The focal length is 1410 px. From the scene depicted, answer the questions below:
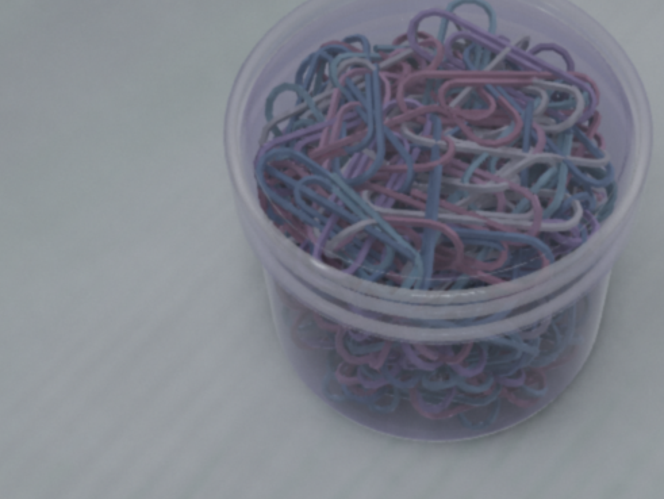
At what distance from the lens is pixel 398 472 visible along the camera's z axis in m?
0.205

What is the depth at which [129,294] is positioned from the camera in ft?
0.739

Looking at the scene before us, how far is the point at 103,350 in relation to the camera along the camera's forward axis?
0.220 m

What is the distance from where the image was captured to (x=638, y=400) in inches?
8.22

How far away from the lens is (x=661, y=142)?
23.6 centimetres

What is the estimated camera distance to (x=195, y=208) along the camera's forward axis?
0.767ft

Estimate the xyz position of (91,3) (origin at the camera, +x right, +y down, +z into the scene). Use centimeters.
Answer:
(-4.4, -4.5, 26.1)

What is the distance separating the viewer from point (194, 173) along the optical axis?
23.8cm

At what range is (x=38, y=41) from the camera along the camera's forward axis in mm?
257

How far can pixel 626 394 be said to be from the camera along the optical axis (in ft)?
0.688

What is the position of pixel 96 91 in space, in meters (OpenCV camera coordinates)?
(-0.041, -0.027, 0.249)
